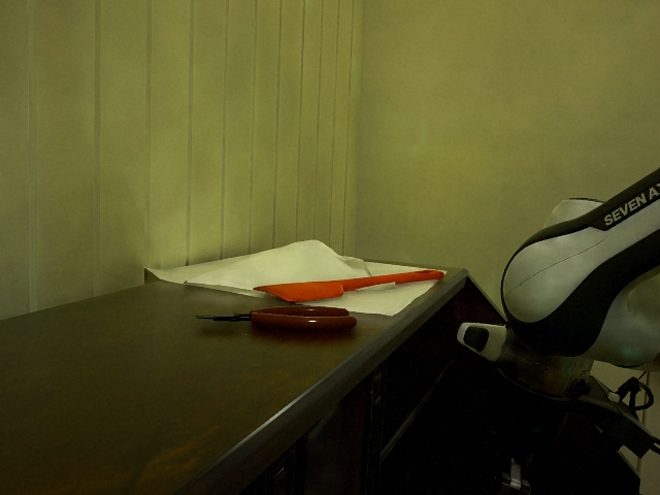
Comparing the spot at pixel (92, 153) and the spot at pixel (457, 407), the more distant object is the spot at pixel (457, 407).
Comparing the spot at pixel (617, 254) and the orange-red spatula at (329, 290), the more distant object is the orange-red spatula at (329, 290).
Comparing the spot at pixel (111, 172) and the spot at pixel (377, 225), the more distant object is the spot at pixel (377, 225).
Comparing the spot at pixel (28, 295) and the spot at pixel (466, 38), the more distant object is the spot at pixel (466, 38).
